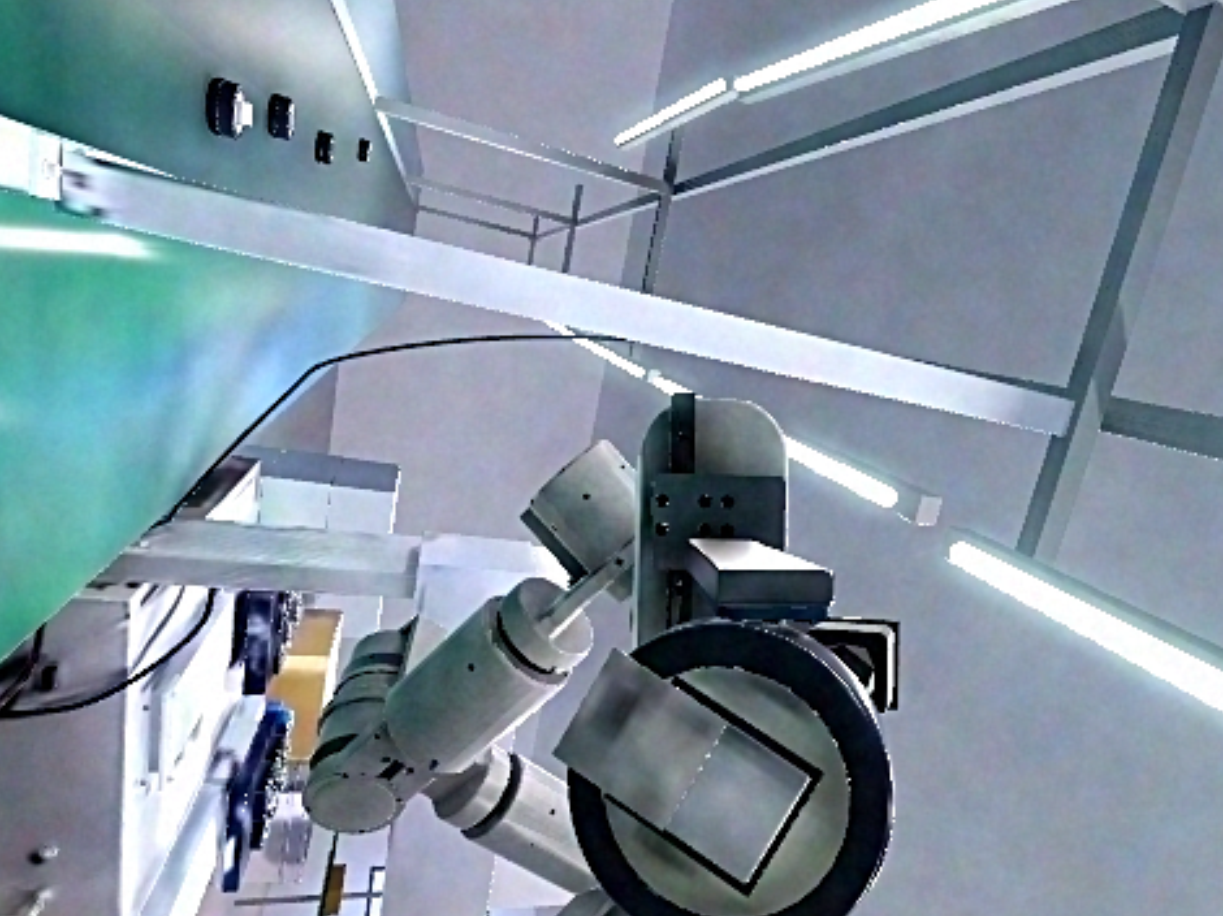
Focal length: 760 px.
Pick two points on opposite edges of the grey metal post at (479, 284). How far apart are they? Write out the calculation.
Actual size ≈ 86.5 cm
Edges: (29, 168), (1064, 435)
Size in pixels = √((1064 - 29)² + (435 - 168)²) = 1069 px
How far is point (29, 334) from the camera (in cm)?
47.9
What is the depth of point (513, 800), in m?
0.593
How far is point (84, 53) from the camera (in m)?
0.508
